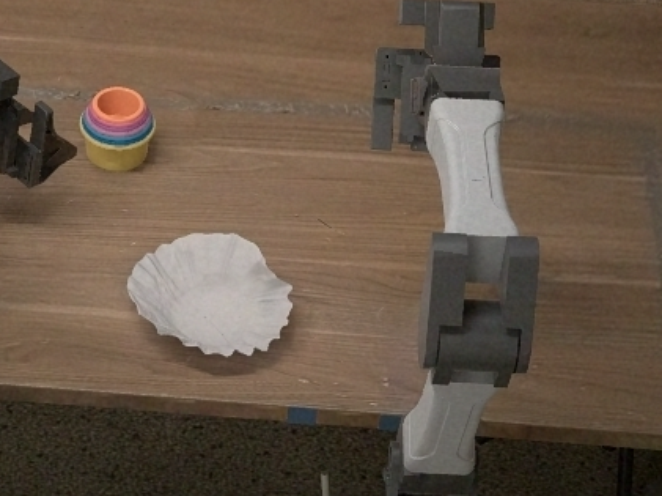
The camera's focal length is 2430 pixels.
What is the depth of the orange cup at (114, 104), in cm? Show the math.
True size ~ 5.9 cm
Edge pixels: (92, 104), (144, 104)
Size in the image = 144 - 92 = 52 px
Distance from the camera = focal length * true size / size in the image = 2430 * 5.9 / 52 = 275.7 cm
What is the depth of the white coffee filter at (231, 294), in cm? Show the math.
True size ~ 16.8 cm
Edge pixels: (129, 294), (287, 294)
Size in the image = 287 - 129 = 158 px
Distance from the camera = focal length * true size / size in the image = 2430 * 16.8 / 158 = 258.4 cm
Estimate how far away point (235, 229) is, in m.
2.711
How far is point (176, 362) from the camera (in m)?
2.551
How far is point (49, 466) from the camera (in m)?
3.588
